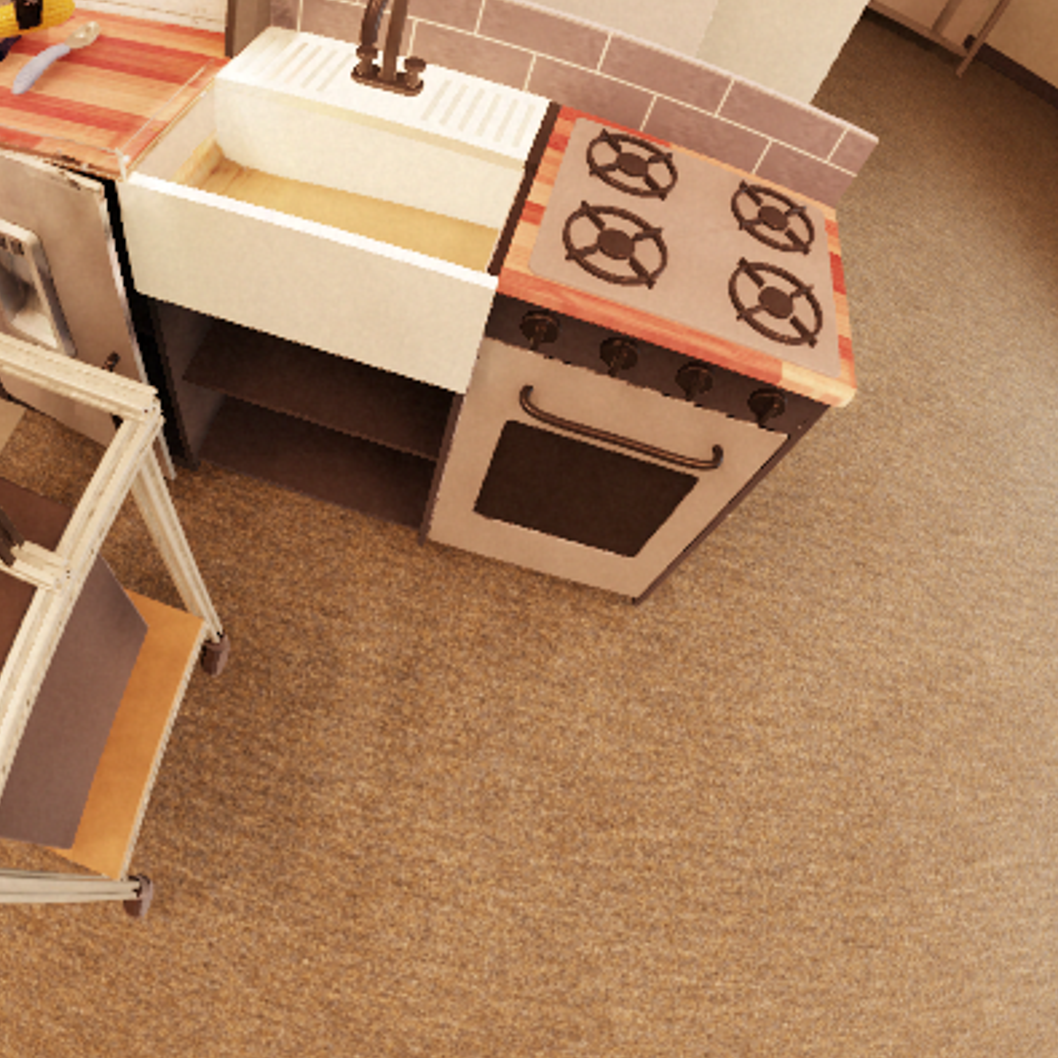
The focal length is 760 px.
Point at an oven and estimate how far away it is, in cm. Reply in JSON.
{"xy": [529, 467], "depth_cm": 80.2}
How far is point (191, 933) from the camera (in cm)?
63.8
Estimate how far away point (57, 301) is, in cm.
65.5
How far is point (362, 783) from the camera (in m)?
0.801
